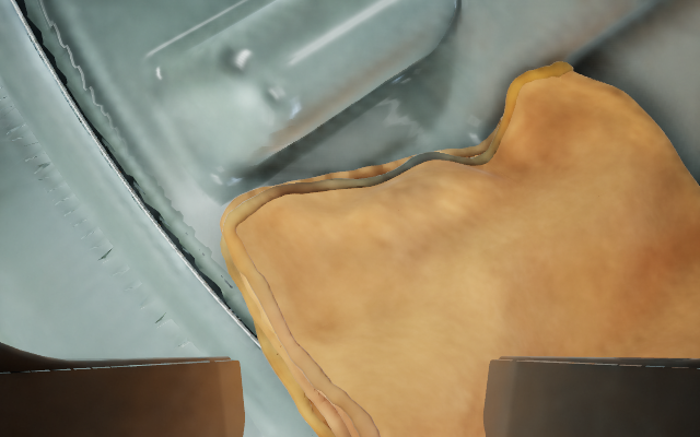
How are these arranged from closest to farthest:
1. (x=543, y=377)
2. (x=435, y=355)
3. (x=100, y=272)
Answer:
1. (x=543, y=377)
2. (x=435, y=355)
3. (x=100, y=272)

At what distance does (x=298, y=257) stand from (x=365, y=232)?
15 mm

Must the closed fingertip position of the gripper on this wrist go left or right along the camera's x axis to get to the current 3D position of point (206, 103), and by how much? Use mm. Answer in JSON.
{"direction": "left", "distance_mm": 30}

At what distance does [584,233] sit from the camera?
0.541 feet

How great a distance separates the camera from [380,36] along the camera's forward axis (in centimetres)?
16.8

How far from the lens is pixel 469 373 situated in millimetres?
148

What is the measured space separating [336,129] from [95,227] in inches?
2.22

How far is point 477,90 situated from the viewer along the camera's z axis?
190 mm

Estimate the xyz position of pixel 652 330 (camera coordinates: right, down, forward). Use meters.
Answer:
(0.059, 0.022, 0.163)

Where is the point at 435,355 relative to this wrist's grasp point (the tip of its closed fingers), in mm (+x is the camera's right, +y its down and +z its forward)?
(13, 1, 33)

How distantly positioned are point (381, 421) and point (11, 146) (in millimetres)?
94

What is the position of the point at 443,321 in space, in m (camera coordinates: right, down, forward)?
(0.017, 0.019, 0.154)

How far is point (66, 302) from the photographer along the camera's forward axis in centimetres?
17.1

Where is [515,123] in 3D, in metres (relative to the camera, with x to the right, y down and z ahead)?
(0.037, -0.021, 0.184)

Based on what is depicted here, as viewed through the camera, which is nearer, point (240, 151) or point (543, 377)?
point (543, 377)

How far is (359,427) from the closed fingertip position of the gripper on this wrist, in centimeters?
2.5

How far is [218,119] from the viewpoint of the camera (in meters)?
0.17

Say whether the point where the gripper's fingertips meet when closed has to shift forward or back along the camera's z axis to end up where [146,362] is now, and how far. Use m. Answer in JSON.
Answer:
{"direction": "back", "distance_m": 0.046}

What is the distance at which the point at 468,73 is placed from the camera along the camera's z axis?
18.9cm

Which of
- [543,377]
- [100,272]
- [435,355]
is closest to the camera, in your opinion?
[543,377]

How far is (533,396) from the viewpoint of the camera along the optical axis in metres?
0.09

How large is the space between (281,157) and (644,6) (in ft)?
0.26

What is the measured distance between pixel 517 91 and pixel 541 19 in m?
0.02

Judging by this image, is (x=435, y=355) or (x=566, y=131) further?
(x=566, y=131)

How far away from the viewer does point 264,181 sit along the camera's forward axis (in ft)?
0.58
